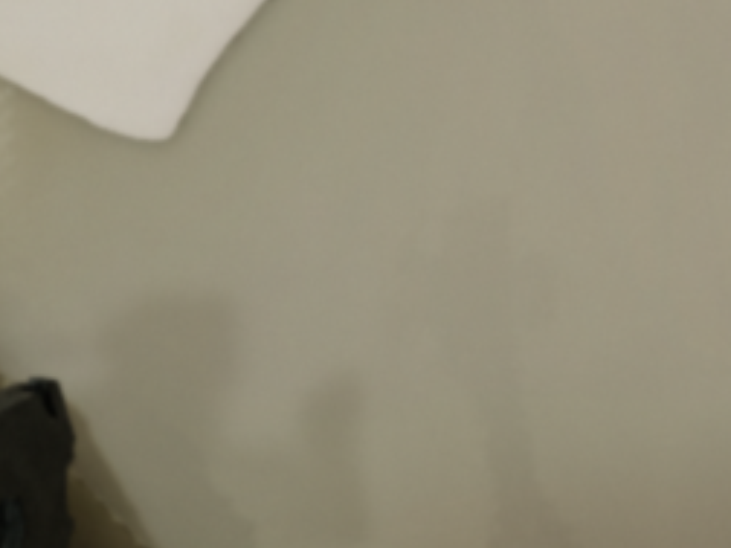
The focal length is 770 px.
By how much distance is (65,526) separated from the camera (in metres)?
0.084

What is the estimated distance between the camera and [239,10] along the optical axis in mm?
366

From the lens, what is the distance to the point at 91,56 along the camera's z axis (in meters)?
0.376

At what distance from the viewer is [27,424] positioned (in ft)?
0.254

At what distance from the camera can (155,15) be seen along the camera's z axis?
14.55 inches

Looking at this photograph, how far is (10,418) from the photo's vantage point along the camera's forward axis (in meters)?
0.074

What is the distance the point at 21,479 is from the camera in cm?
7.6
